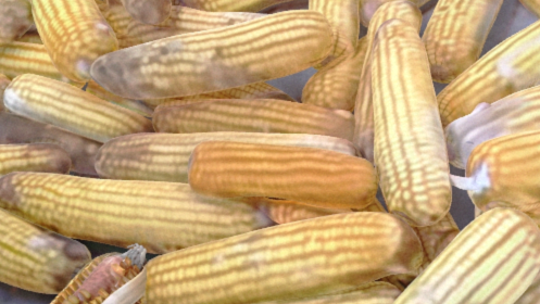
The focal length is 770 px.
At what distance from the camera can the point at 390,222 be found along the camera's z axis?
20.22 inches

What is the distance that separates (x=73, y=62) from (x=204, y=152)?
0.128 meters

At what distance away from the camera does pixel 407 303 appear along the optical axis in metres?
0.474

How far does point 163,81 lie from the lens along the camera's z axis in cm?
58.5

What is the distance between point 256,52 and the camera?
60.3cm

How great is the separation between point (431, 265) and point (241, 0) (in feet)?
1.098

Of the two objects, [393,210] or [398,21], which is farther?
[398,21]

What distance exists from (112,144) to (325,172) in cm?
17.6

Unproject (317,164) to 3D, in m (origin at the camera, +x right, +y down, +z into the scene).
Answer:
(0.033, 0.009, 0.539)

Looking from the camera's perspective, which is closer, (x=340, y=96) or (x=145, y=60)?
(x=145, y=60)

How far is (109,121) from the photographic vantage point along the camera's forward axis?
2.056ft

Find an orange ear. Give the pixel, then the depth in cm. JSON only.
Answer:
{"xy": [354, 175], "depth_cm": 54.0}

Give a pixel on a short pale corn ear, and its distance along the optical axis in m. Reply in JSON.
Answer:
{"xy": [24, 89], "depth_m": 0.631}

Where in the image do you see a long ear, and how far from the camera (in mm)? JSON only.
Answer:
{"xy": [334, 263], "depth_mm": 506}

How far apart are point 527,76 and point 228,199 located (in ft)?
0.915

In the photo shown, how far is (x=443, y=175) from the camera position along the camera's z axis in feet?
1.747

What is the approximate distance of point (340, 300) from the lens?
1.694 feet

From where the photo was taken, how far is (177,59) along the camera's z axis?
23.06 inches

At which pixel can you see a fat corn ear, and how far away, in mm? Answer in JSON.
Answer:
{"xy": [30, 257], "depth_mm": 536}

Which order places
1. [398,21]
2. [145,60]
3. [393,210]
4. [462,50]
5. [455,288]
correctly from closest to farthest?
1. [455,288]
2. [393,210]
3. [145,60]
4. [398,21]
5. [462,50]

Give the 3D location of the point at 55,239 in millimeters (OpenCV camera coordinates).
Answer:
(-152, 62, 549)
